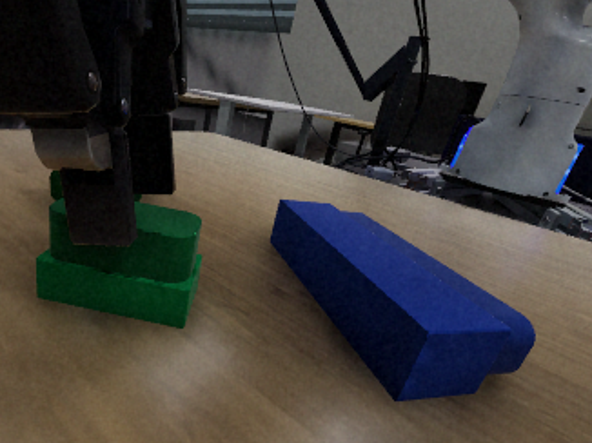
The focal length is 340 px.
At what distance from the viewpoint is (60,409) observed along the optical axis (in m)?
0.086

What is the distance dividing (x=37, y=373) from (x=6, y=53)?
0.094 meters

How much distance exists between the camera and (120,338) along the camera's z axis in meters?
0.117

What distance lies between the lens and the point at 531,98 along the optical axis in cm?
60.8

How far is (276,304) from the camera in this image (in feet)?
0.559

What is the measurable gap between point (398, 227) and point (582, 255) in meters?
0.188

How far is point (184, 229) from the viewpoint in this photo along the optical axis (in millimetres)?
127

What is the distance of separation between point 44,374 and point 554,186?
72.5cm

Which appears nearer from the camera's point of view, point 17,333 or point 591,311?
point 17,333

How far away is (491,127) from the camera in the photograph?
2.133 feet

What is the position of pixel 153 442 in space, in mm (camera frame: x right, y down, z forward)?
(-42, 62, 89)

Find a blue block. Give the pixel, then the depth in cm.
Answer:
(447, 342), 13.1 cm

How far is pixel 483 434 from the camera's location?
135mm

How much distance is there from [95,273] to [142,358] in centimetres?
3.8

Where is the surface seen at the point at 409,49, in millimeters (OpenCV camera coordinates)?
(228, -393, 861)

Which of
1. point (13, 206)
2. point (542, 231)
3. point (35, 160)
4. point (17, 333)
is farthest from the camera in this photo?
point (542, 231)

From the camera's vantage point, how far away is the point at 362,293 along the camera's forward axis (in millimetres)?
153

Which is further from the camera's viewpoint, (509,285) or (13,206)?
(509,285)
